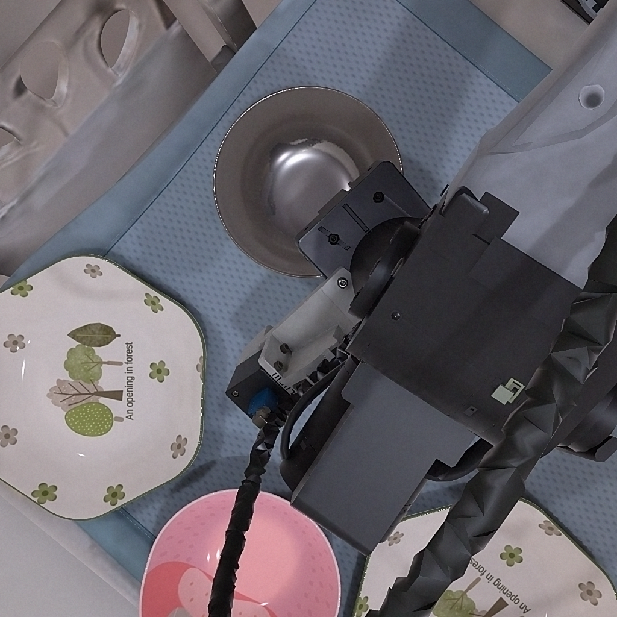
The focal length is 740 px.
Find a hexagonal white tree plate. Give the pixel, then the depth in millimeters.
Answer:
(105, 381), 573 millimeters

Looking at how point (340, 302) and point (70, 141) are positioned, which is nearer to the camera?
point (340, 302)

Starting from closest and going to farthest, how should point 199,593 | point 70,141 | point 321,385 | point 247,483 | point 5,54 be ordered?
point 321,385
point 247,483
point 5,54
point 199,593
point 70,141

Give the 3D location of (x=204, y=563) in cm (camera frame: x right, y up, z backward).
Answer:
(-7.9, -19.4, -56.3)

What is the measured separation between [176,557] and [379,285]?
39.1 centimetres

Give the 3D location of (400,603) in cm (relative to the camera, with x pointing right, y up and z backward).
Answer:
(1.9, -6.2, -15.5)

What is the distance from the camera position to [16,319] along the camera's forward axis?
1.852ft

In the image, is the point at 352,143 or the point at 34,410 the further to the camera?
the point at 34,410

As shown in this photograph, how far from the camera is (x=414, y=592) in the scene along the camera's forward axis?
0.15m

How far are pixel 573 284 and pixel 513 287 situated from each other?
0.01m

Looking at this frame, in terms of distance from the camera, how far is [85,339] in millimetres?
573

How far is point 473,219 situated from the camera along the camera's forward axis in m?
0.19

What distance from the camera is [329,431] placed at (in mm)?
299

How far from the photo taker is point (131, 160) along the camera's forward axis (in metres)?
0.69

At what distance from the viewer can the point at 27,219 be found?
2.073ft

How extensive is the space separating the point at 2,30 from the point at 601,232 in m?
0.41

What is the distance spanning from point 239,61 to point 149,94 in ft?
0.35

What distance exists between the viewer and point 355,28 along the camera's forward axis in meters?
0.56
